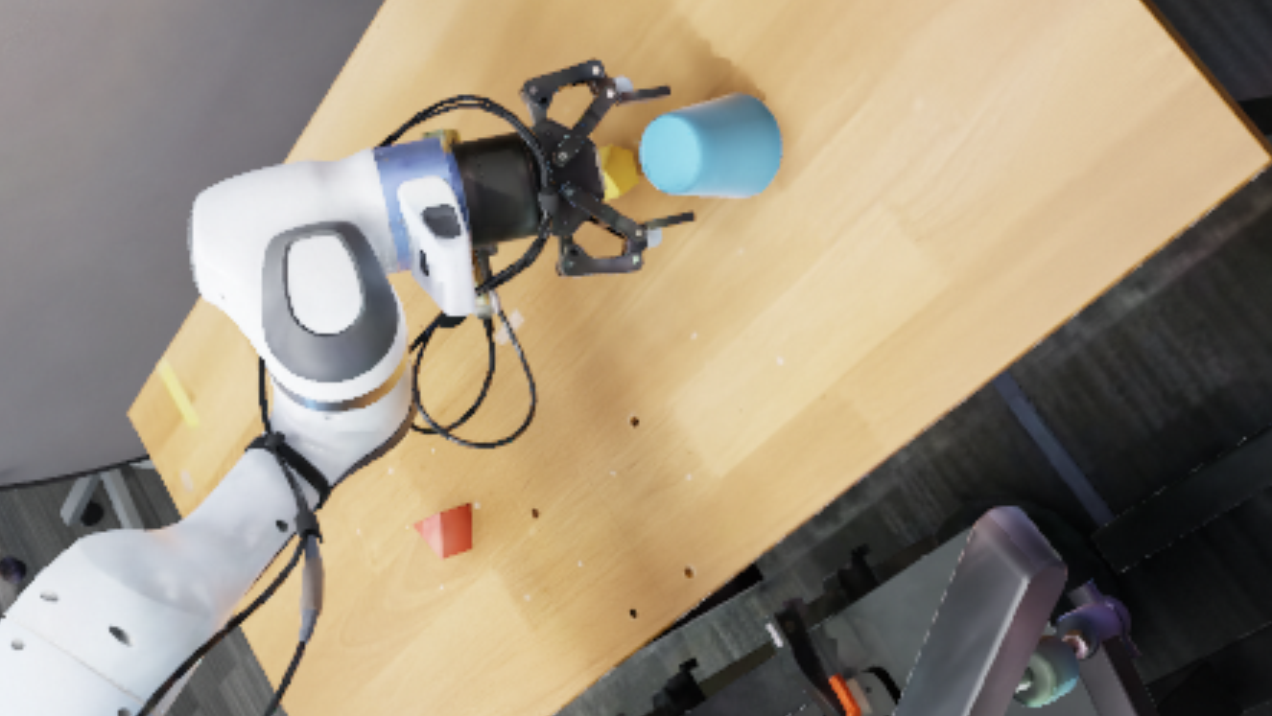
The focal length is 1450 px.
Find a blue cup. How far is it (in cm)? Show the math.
Position in the image: (738, 125)
Opposite edges: (645, 172), (779, 134)
Size in the image = sqrt((779 - 645)^2 + (172 - 134)^2) = 139 px
Physical size: about 10.4 cm
Distance = focal length * physical size / size in the image = 1450 * 10.4 / 139 = 108.5 cm
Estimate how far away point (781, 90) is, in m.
1.052
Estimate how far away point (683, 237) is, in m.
1.138
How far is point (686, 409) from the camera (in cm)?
117.0
